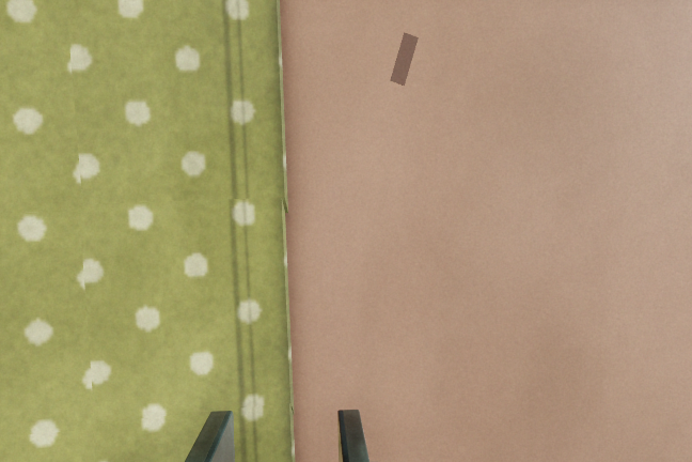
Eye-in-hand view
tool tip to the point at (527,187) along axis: 5 centimeters
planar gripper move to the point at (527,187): right by 10 centimeters and up by 8 centimeters
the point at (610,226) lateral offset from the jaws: right by 13 centimeters
